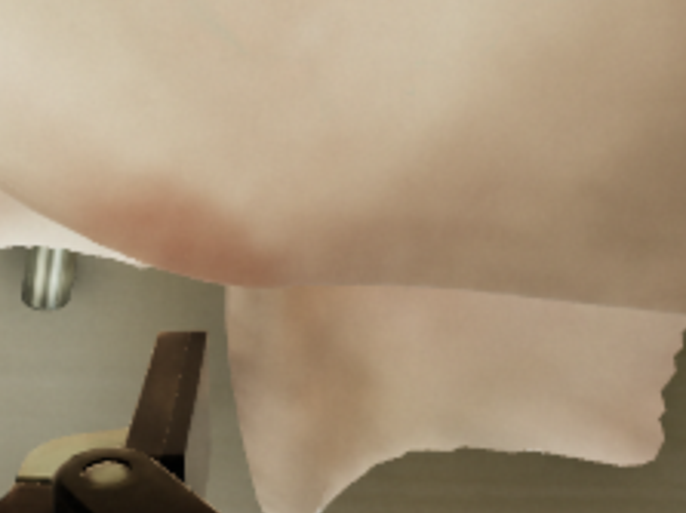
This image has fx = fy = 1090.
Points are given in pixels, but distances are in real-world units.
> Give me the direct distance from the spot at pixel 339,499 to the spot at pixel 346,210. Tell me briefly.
Around 14.4 cm, point to point.
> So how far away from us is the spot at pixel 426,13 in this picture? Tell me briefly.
Roughly 7.7 cm from the viewpoint.
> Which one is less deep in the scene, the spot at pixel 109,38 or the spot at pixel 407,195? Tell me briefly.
The spot at pixel 109,38 is nearer.
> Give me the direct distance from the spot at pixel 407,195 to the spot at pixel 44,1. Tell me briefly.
~3.4 cm
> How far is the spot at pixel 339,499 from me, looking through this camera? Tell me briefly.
I'd say 22.2 cm.
